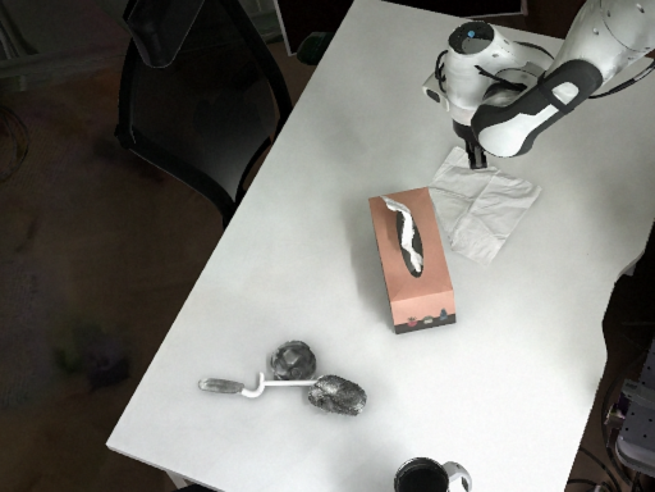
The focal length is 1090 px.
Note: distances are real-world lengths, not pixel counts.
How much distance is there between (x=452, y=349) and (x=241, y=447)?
0.426m

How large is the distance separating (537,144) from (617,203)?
21.2 cm

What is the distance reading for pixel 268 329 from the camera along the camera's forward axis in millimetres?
2085

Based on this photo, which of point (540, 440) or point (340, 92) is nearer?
point (540, 440)

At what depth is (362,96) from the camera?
2371mm

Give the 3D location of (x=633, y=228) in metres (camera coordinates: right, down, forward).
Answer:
(0.590, -0.033, 2.095)

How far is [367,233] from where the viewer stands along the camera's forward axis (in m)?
2.174

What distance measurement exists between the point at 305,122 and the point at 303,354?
569 millimetres

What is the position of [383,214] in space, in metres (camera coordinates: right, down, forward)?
(0.105, -0.059, 2.044)

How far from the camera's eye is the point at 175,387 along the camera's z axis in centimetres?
204.5

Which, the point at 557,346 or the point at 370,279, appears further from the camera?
the point at 370,279

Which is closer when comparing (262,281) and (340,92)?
(262,281)

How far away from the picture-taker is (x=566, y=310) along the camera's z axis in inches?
79.51

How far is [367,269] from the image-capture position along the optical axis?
2128 mm

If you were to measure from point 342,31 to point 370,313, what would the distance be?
744mm

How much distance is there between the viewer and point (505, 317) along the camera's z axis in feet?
6.659

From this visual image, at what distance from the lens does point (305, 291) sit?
2.121 metres
